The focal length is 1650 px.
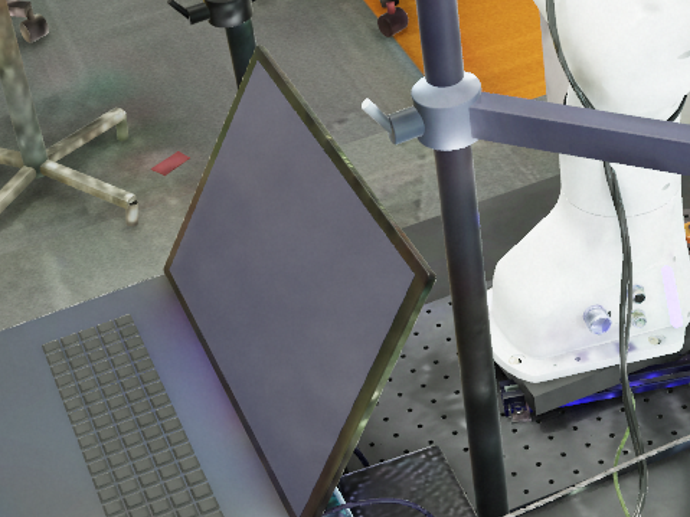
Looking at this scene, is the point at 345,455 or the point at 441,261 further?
the point at 441,261

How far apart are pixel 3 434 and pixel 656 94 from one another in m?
0.654

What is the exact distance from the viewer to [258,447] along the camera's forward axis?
143.2 centimetres

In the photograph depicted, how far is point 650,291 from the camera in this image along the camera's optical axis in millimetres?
1558

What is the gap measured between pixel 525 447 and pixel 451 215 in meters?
0.477

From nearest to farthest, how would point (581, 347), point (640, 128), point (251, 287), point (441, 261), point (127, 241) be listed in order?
1. point (640, 128)
2. point (251, 287)
3. point (581, 347)
4. point (441, 261)
5. point (127, 241)

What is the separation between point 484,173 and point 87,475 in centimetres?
189.8

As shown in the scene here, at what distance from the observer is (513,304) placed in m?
1.577

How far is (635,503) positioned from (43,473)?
1.744ft

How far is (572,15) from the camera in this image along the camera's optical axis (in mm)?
1389

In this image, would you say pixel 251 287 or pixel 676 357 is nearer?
pixel 251 287

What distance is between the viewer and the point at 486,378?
1.236 metres

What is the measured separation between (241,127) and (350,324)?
0.992 ft

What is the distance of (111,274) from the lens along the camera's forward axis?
10.381 ft

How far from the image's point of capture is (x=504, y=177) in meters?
3.219

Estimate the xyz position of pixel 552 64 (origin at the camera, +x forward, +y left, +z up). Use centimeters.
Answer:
(298.2, -37.3, 35.0)

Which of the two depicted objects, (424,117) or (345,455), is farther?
(345,455)

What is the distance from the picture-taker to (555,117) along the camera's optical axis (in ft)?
3.413

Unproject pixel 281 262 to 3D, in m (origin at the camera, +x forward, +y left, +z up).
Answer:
(1.442, 0.055, -0.004)

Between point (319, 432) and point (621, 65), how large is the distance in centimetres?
38.5

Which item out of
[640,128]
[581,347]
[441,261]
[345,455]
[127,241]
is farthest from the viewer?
[127,241]

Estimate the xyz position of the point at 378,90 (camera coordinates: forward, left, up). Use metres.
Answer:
(3.545, -0.071, 0.361)

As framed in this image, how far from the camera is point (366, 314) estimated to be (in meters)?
1.307
